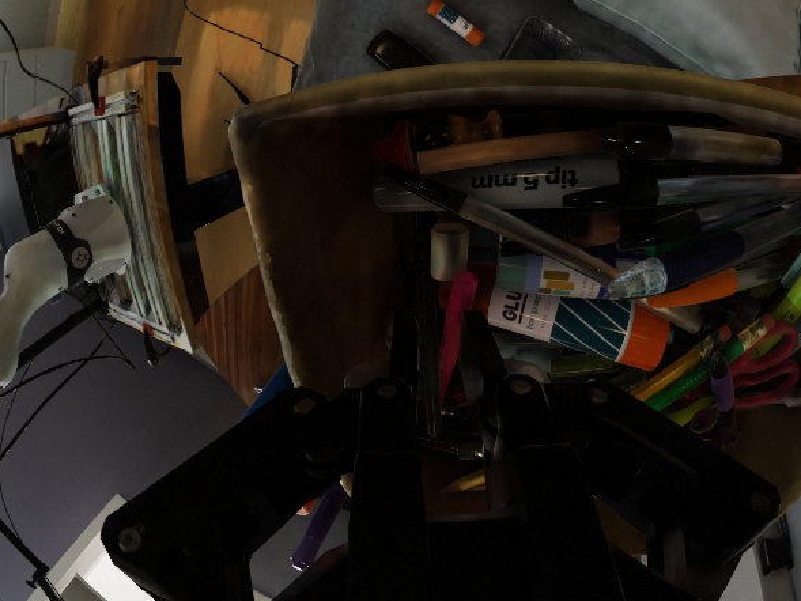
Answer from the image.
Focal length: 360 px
so is the spot at column 526, row 350 left of the tool tip or what

No.

Under 24cm from my fingertips to the spot at column 450, row 469?

Yes.

Is the spot at column 340, row 324 left or right of the gripper, and by how much, in cm? Tell me briefly.

From here, 3.5cm to the left.

how much further does the gripper need to advance to be level with the spot at column 526, row 350
Report lengths in cm. Tell me briefly.

Roughly 3.6cm.

Tell me the along-axis distance from the gripper's tips to the spot at column 340, row 324. Report lengths in cm. Tell me briefly.

1.1cm in the pointing direction.

